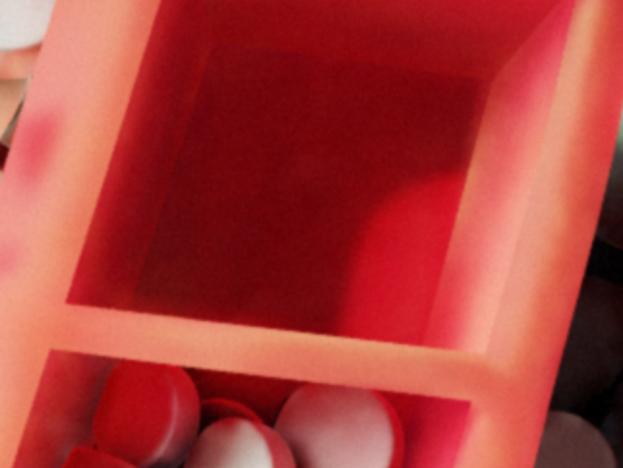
Q: Estimate how far from the lens point 447,387 is.
A: 0.232 meters
Q: Estimate how far from the lens point 567,298 is.
A: 0.241 meters
Q: Estimate how far from the lens point 416,159 is.
A: 0.334 meters
Q: Estimate how far from the lens point 523,403 is.
A: 0.233 meters
Q: Estimate how far from the lens point 567,439 is.
A: 0.331 meters
Q: Estimate how far from the lens point 473,151 is.
A: 0.339 meters
